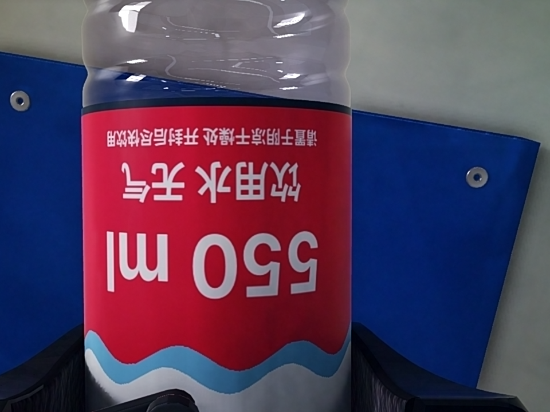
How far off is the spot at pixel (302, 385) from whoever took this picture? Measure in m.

approximately 0.143 meters

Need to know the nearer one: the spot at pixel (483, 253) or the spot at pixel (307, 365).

the spot at pixel (307, 365)

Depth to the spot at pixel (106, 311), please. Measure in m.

approximately 0.144 meters

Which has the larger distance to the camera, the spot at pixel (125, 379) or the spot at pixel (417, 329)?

the spot at pixel (417, 329)

